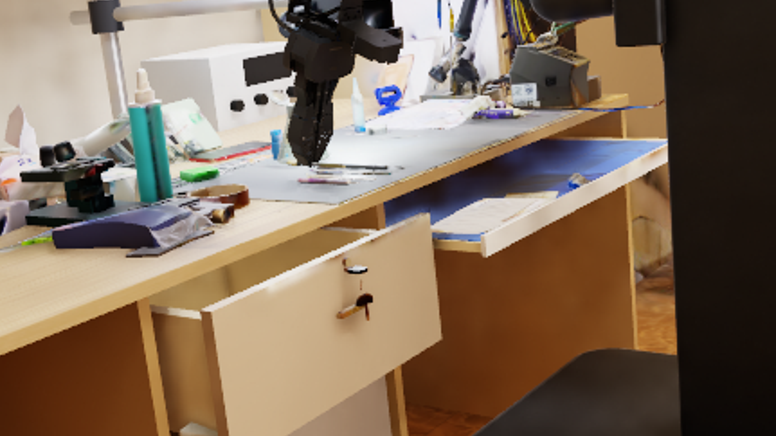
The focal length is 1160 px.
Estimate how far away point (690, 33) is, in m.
1.358
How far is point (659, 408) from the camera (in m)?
1.664
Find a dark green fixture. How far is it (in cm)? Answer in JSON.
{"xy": [83, 181], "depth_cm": 150.9}
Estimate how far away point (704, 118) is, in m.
1.373
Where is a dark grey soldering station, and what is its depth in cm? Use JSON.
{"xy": [560, 81], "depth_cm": 203.3}
